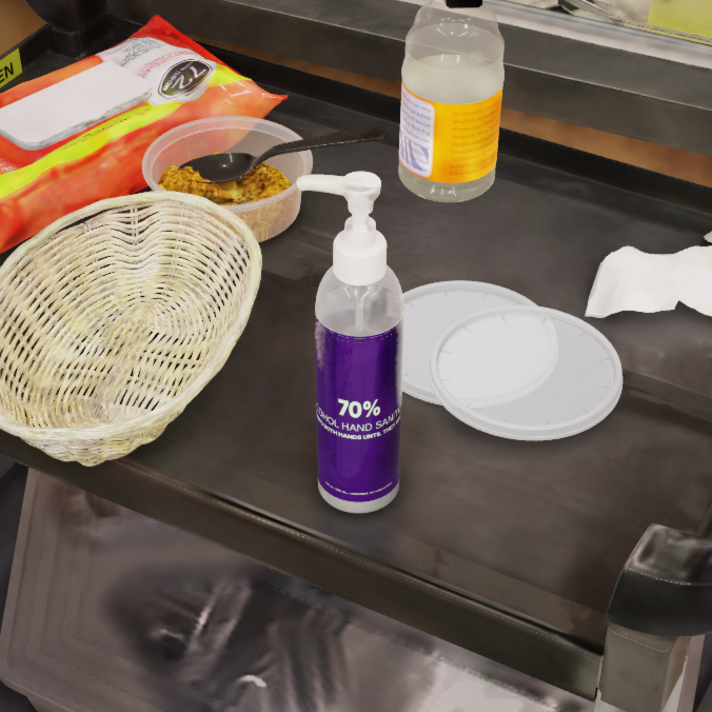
Looking through the camera, the purple pump bottle at pixel (367,485) is about 93.9cm away.
The image puts the plastic lid at pixel (561,376) at a depth of 103.1cm.
The estimated depth of the spot at (177,499) from the camera is 97.6cm.
The image puts the beige woven basket at pixel (127,433) at a depth of 94.5cm.
